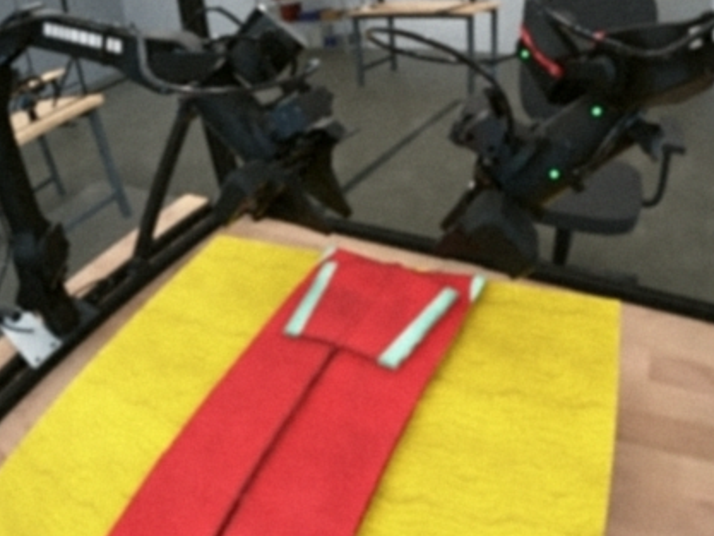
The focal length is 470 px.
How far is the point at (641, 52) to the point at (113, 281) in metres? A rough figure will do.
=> 0.74 metres
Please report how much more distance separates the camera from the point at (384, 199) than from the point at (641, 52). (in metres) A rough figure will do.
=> 2.14 metres
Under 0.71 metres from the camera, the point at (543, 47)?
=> yes
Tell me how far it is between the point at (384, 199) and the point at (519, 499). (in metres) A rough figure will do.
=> 2.15 metres
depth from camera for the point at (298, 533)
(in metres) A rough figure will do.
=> 0.27 metres
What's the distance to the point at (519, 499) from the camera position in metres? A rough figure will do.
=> 0.27 metres
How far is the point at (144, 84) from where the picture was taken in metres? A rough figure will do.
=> 0.41 metres
